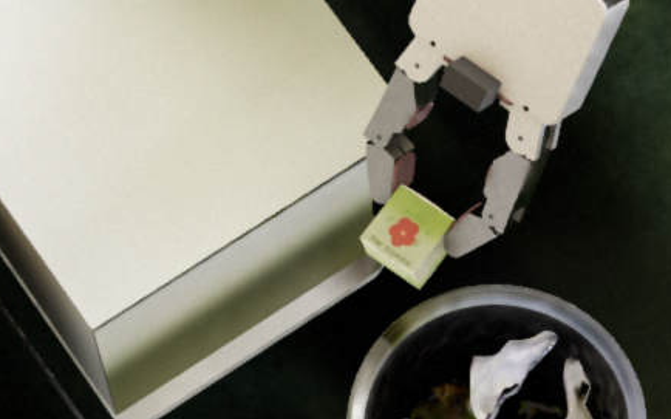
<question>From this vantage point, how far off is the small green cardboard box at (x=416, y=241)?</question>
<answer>approximately 2.85 m</answer>
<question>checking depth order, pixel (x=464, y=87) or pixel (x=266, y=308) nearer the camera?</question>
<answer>pixel (x=464, y=87)</answer>
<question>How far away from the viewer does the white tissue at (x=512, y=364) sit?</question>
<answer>approximately 3.12 m</answer>
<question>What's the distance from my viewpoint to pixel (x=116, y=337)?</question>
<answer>approximately 3.05 m</answer>
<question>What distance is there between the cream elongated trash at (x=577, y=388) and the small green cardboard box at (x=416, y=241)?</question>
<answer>approximately 0.36 m</answer>
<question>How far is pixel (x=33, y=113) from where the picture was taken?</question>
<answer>approximately 3.00 m</answer>
